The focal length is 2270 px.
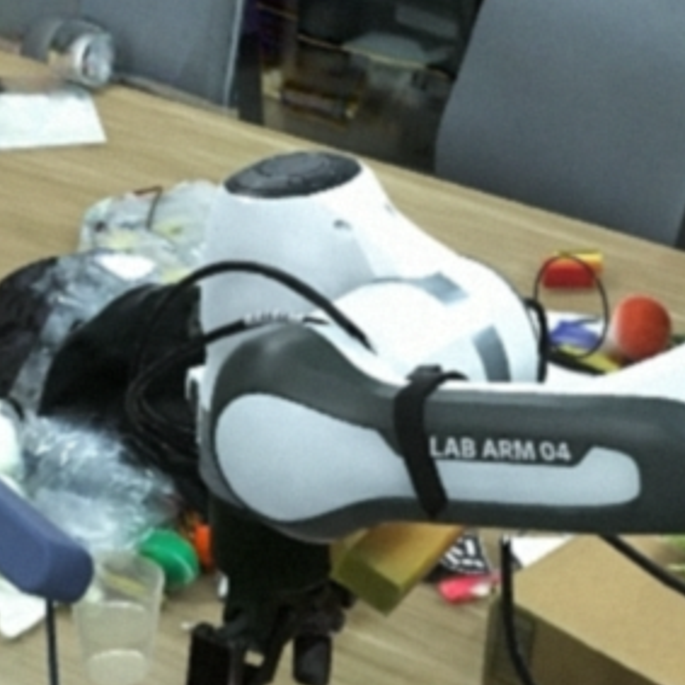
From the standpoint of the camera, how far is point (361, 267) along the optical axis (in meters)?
1.099

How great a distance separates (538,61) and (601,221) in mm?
233

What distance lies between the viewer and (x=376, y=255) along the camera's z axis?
1094 mm

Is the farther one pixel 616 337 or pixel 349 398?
pixel 616 337

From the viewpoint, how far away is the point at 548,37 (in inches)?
122.48

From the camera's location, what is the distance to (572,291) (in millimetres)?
2822

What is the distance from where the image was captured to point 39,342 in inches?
99.30

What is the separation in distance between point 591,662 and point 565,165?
4.801 ft

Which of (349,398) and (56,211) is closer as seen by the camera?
(349,398)

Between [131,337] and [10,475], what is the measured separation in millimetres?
238

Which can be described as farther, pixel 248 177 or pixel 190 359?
pixel 190 359

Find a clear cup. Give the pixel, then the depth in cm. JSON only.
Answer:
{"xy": [114, 649], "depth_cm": 205.7}

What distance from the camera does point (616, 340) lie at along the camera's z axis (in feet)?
8.707

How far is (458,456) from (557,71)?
7.166 feet

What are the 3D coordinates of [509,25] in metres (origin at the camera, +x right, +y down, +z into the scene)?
(0.227, -0.432, 3.156)

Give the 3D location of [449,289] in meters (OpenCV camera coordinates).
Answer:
(0.050, -0.025, 1.084)

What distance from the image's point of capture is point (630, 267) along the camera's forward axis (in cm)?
288.6

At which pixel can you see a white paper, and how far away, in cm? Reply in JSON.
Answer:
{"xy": [61, 131], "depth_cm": 317.1}

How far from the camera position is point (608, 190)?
10.109 feet
